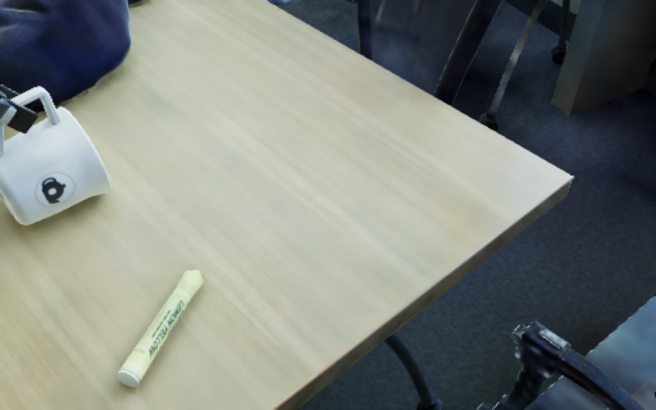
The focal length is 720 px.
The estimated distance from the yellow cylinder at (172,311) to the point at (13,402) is 140 mm.
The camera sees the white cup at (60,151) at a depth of 675 mm.
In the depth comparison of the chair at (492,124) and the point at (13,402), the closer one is the point at (13,402).
